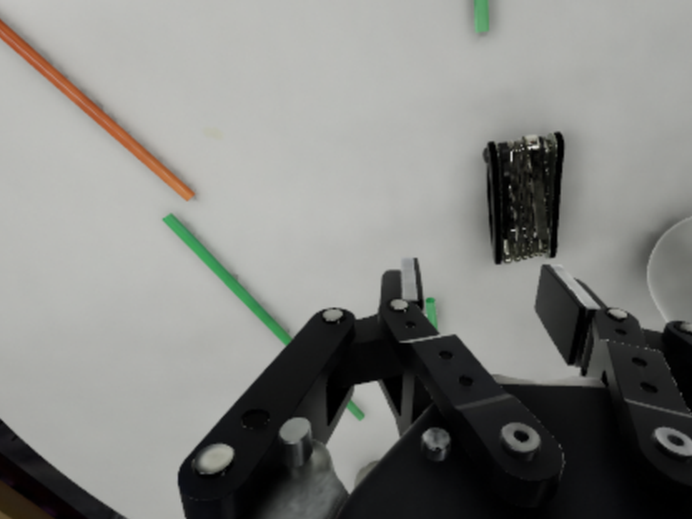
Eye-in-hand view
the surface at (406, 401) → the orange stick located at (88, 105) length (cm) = 27.7
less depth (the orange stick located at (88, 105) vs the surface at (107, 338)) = orange stick located at (88, 105)
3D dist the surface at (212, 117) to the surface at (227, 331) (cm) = 18.1
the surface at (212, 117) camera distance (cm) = 27.3
